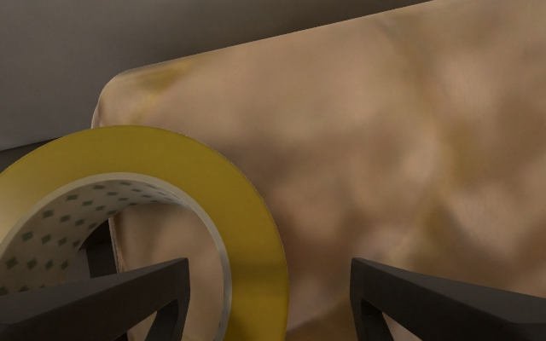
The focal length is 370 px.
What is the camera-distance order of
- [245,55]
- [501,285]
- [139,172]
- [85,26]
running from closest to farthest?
1. [139,172]
2. [501,285]
3. [245,55]
4. [85,26]

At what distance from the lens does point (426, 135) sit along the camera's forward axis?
18.0 cm

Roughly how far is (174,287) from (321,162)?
97 mm

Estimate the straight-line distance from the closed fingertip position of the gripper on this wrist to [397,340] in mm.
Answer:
74

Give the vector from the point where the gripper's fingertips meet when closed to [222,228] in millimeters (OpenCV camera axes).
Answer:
(-16, -15, 5)

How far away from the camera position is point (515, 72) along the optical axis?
19.0 centimetres

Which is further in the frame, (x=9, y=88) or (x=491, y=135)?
(x=9, y=88)

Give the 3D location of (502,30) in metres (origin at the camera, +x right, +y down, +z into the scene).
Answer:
(0.123, -0.075, 0.197)

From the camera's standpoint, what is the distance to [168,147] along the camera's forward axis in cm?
13.2

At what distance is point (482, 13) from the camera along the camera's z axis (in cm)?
20.0

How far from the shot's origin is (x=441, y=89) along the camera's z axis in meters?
0.187

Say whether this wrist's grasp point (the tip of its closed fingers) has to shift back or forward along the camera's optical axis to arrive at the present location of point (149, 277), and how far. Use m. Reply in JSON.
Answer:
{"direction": "back", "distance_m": 0.036}

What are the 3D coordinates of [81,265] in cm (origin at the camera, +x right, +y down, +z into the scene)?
(-31.1, 15.5, 60.0)

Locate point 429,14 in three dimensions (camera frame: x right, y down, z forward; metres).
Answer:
(0.085, -0.084, 0.200)

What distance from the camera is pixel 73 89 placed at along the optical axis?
409 mm

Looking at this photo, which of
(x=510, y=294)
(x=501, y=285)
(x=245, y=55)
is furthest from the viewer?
(x=245, y=55)

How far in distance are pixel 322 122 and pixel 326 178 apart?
0.029 metres

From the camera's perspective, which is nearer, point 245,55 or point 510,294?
point 510,294

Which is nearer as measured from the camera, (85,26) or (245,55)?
(245,55)

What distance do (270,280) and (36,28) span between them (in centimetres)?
32.3

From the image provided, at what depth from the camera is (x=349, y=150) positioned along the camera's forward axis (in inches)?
6.98

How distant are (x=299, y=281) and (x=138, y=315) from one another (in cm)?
9.4

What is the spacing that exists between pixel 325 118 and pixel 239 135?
43mm

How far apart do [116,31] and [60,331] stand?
1.141ft

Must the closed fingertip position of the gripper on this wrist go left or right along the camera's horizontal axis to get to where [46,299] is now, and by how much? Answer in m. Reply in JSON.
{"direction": "left", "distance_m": 0.033}

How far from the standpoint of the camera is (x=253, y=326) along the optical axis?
115 mm

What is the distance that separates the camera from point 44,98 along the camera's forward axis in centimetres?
41.2
